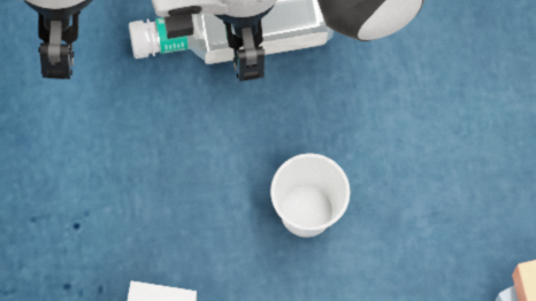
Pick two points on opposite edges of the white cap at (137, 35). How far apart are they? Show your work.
Real span: about 3.5 cm
Opposite edges: (135, 21), (141, 57)
Span in pixels = sqrt((141 - 135)^2 + (57 - 21)^2) = 36 px
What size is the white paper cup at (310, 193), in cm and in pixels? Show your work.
Real span: about 7.5 cm
Opposite edges: (287, 161), (332, 224)
Span in pixels = sqrt((332 - 287)^2 + (224 - 161)^2) = 77 px
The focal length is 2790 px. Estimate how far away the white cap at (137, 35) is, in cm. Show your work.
Distance from the camera = focal length * real span / span in pixels = 2790 * 3.5 / 36 = 271.2 cm
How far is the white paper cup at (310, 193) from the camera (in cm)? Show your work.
Distance from the camera = focal length * real span / span in pixels = 2790 * 7.5 / 77 = 271.8 cm
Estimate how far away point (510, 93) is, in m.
2.792
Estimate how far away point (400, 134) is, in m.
2.774
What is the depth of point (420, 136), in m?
2.775
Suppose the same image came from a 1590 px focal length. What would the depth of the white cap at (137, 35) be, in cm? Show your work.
Distance from the camera = focal length * real span / span in pixels = 1590 * 3.5 / 36 = 154.6 cm
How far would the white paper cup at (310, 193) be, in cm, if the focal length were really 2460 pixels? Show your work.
Distance from the camera = focal length * real span / span in pixels = 2460 * 7.5 / 77 = 239.6 cm
